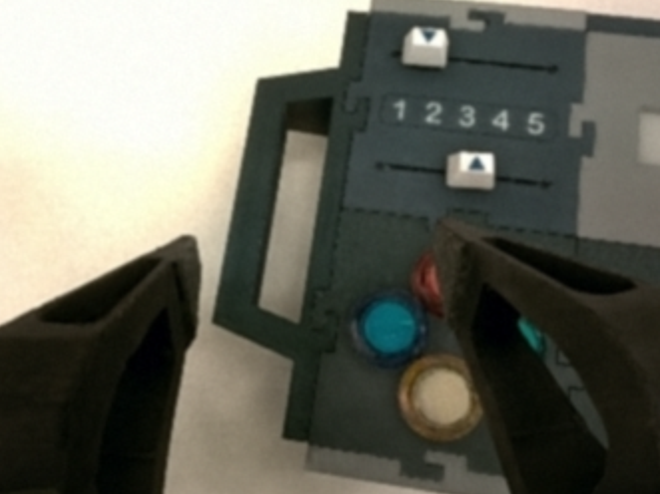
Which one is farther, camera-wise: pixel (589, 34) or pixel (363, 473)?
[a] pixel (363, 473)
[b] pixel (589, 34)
b
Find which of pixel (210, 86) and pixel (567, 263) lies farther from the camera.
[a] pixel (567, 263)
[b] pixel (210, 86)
b
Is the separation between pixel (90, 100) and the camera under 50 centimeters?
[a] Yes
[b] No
a
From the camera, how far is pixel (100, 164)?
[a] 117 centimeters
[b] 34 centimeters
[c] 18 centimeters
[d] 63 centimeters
b
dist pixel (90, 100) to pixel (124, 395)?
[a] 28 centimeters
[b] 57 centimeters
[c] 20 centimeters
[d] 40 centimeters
a
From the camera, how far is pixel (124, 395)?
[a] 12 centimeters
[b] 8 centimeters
a
